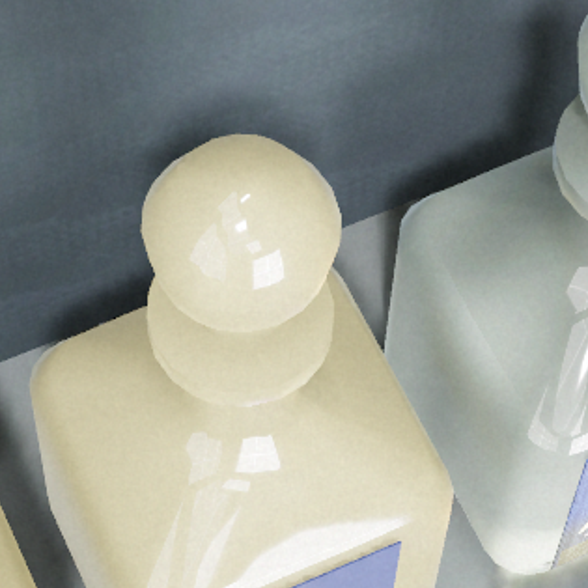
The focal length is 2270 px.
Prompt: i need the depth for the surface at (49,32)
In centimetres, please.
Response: 48.2

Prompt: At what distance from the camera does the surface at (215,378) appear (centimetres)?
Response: 45.0

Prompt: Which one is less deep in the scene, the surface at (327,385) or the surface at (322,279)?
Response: surface at (322,279)

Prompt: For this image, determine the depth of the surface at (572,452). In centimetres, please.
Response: 50.6

